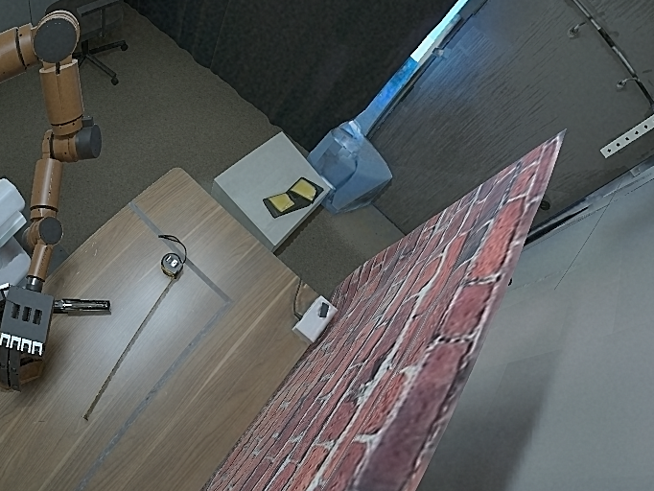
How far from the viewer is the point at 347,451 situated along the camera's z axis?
1.323 feet

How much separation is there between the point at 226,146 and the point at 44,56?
66.31 inches

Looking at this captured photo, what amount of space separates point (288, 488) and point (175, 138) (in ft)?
7.45

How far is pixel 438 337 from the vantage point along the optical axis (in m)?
0.45

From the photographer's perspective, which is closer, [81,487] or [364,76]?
[81,487]

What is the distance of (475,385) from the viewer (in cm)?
155.7

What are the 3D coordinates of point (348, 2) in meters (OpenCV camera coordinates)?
(0.078, -1.183, 1.691)

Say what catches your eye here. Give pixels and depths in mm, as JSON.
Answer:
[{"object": "white power strip", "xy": [325, 313], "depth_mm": 1224}]

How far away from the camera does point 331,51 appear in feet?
6.46

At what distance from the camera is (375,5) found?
65.15 inches

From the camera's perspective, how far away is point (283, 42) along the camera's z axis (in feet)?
6.91

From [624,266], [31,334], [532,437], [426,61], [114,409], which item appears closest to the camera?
[31,334]

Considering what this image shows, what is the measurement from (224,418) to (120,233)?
2.086 feet

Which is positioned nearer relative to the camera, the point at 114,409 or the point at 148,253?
the point at 114,409

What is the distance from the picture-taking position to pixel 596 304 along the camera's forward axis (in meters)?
1.21

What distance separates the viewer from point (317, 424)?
0.59 metres

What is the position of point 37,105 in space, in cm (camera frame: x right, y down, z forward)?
(-190.1, -91.8, 202.8)

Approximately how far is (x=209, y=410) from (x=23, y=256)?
86.4 centimetres
